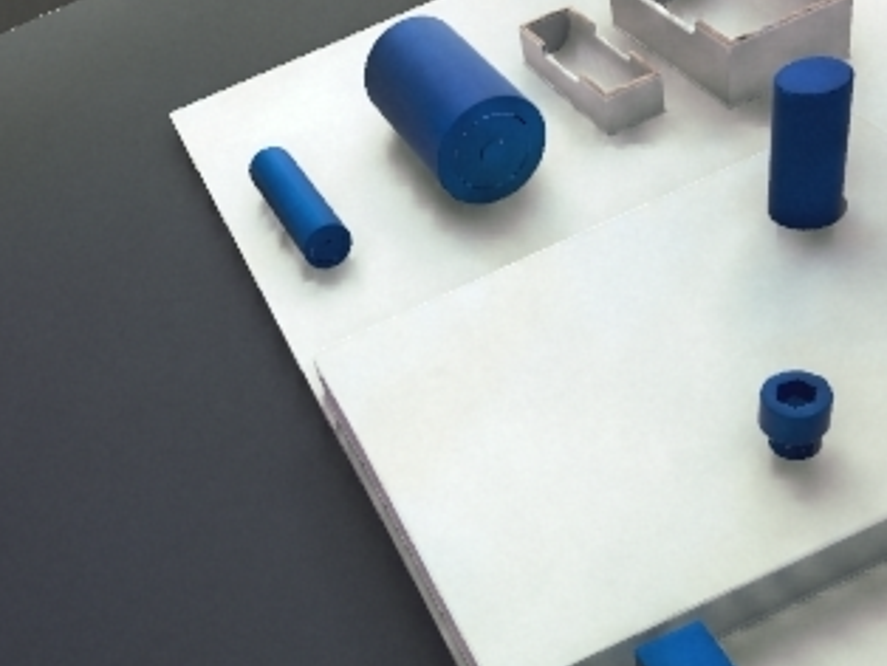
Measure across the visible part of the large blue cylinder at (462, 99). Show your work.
True size ~ 3.1 cm
Edges: (412, 150), (495, 67)
Apparent size = sqrt((495 - 412)**2 + (150 - 67)**2) = 117 px
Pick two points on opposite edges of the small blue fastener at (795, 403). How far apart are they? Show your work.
True size ~ 1.8 cm
Edges: (795, 369), (795, 459)
Apparent size = 459 - 369 = 90 px
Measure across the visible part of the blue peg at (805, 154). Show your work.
True size ~ 3.8 cm
Edges: (799, 230), (815, 56)
Apparent size = sqrt((815 - 799)**2 + (230 - 56)**2) = 175 px
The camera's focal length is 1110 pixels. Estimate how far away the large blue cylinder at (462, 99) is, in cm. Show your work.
Distance from the camera = focal length * true size / apparent size = 1110 * 3.1 / 117 = 29.4 cm
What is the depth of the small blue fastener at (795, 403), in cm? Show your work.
Distance from the camera = focal length * true size / apparent size = 1110 * 1.8 / 90 = 22.2 cm
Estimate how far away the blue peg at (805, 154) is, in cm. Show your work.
Distance from the camera = focal length * true size / apparent size = 1110 * 3.8 / 175 = 24.1 cm
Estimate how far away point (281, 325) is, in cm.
30.2
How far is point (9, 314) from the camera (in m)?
0.35
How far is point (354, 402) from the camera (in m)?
0.26
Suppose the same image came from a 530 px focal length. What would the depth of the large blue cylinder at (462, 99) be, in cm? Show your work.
Distance from the camera = focal length * true size / apparent size = 530 * 3.1 / 117 = 14.0 cm
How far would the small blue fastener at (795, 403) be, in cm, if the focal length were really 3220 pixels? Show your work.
Distance from the camera = focal length * true size / apparent size = 3220 * 1.8 / 90 = 64.4 cm
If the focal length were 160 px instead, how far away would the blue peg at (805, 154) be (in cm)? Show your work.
Distance from the camera = focal length * true size / apparent size = 160 * 3.8 / 175 = 3.5 cm
